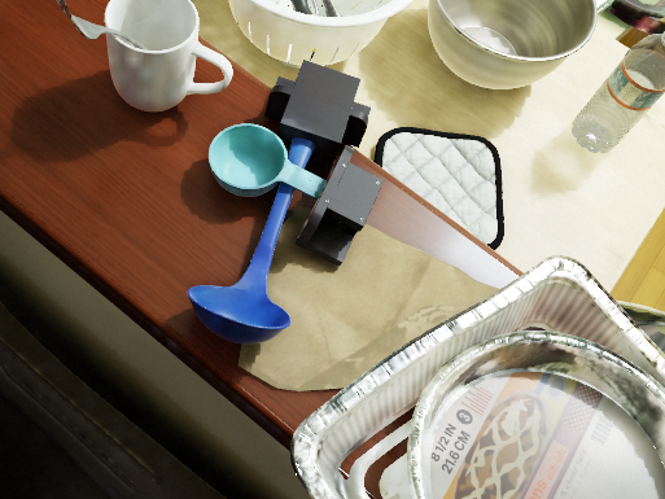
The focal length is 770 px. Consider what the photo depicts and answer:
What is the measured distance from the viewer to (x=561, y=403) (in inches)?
26.10

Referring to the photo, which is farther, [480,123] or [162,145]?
[480,123]

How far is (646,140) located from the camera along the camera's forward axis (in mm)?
1057

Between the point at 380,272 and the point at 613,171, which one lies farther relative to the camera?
the point at 613,171

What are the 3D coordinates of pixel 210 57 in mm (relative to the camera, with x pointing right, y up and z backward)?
(-109, 172, -683)

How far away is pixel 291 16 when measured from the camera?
2.723 feet

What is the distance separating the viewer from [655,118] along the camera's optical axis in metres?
1.079

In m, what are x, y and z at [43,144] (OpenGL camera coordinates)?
(-0.270, 0.098, -0.701)

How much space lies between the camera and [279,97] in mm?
733

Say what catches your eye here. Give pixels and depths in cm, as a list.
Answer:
- plastic water bottle (656, 75): 89.2 cm
- white mug (166, 43): 74.4 cm
- bowl (542, 3): 106.6 cm

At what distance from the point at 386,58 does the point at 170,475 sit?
63.4 centimetres

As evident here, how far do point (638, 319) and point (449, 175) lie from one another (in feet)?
2.014

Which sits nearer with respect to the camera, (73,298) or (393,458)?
(393,458)

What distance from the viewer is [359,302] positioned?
688mm

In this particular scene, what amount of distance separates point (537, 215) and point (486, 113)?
0.158 metres

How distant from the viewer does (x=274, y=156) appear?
28.63 inches

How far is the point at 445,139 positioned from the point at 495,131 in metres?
0.082

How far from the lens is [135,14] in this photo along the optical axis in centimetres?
70.5
